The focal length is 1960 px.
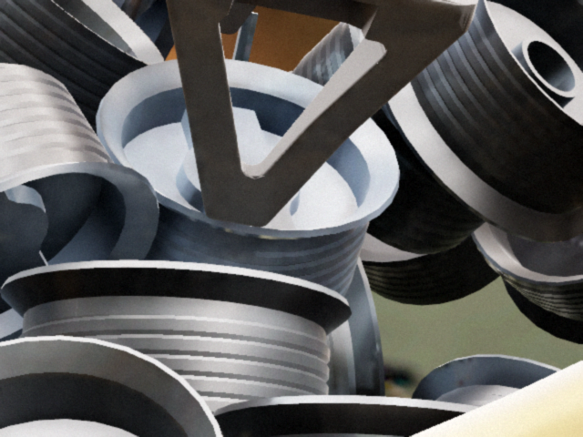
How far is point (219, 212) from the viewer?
17.67 inches

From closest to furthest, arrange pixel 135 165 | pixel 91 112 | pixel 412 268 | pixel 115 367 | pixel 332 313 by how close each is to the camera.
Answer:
pixel 115 367 → pixel 332 313 → pixel 135 165 → pixel 91 112 → pixel 412 268

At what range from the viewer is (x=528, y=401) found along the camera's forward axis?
0.13 metres

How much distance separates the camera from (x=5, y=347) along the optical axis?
360 millimetres

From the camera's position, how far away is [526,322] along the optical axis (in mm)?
622

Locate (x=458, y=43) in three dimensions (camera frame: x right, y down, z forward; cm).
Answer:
(4.1, -4.3, 48.6)

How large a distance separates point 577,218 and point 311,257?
8.4 centimetres

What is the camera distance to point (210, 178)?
1.450 ft

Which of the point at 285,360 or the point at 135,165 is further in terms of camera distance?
the point at 135,165

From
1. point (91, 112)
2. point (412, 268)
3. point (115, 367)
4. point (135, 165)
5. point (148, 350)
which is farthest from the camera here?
point (412, 268)

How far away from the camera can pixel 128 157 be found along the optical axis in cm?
49.3

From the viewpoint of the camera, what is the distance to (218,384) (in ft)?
1.28

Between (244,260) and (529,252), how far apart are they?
12.8 centimetres

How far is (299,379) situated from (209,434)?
61 millimetres

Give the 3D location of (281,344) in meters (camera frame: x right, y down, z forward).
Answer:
(-0.002, 0.026, 0.402)

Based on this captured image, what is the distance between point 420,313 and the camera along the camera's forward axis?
62.2 centimetres

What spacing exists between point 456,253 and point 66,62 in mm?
143

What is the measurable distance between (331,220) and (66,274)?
108mm

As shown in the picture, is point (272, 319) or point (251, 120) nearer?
point (272, 319)

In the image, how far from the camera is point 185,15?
0.41 meters

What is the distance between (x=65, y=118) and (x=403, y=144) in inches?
4.33

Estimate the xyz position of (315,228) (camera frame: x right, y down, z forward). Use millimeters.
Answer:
(6, 2, 458)

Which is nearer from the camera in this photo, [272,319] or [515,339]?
[272,319]
